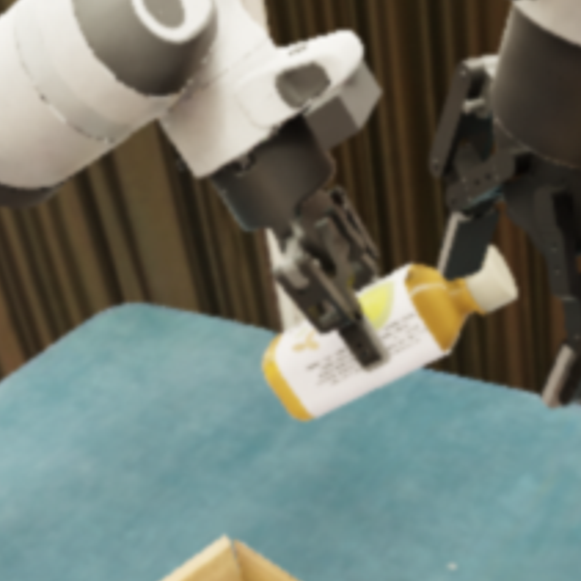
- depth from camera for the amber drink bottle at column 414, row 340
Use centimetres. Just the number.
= 71.9
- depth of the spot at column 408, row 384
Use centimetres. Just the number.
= 104.3
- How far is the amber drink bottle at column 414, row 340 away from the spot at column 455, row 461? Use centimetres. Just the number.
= 24.9
